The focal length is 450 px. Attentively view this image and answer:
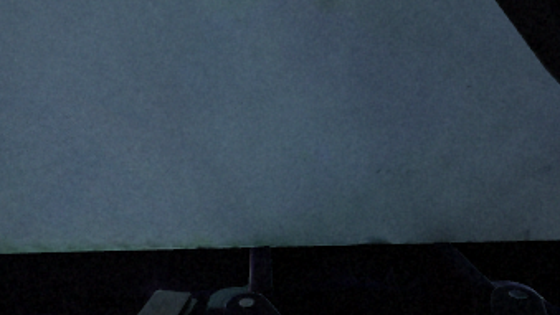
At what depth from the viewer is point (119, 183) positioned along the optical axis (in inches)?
5.87

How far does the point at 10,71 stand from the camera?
140 millimetres

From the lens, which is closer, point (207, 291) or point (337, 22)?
point (337, 22)

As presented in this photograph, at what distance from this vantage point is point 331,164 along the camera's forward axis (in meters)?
0.151

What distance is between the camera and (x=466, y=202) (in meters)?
0.156

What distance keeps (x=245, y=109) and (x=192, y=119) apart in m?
0.018

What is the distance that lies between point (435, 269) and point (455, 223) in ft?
0.057

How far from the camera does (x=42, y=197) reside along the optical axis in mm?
149

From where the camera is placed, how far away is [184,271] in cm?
16.2

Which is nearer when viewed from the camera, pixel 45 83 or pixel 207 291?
pixel 45 83

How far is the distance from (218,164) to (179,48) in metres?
0.039

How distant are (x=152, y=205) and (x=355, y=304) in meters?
0.083

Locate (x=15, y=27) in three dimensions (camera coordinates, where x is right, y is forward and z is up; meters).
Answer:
(-0.082, 0.137, 0.041)

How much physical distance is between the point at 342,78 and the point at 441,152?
1.64 inches

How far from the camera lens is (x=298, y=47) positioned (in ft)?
0.467

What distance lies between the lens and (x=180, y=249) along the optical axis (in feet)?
0.526

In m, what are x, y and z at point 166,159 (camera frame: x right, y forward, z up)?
(-0.038, 0.148, -0.001)

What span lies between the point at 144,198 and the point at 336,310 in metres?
0.082

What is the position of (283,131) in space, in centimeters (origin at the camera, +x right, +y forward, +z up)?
(0.1, 14.8, 0.9)

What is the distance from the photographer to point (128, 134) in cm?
14.6
